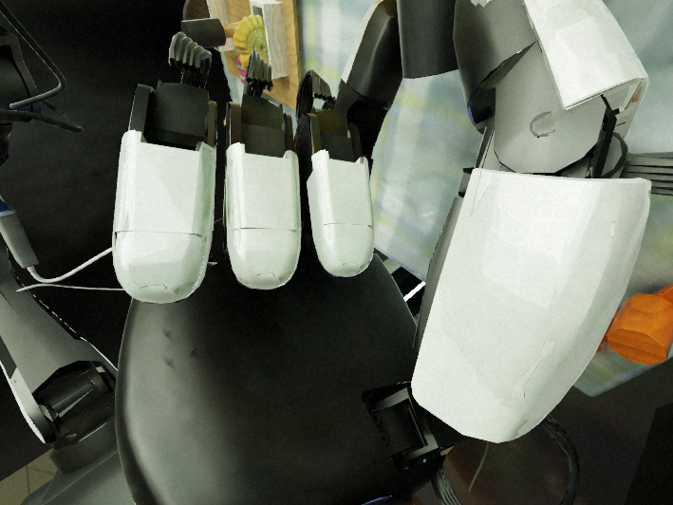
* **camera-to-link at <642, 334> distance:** 12.4 centimetres
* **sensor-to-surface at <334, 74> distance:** 23.7 centimetres
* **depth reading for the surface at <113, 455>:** 36.7 centimetres
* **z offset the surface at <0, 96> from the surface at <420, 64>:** 13.8 centimetres
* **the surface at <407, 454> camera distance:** 7.4 centimetres
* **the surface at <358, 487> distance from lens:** 6.3 centimetres
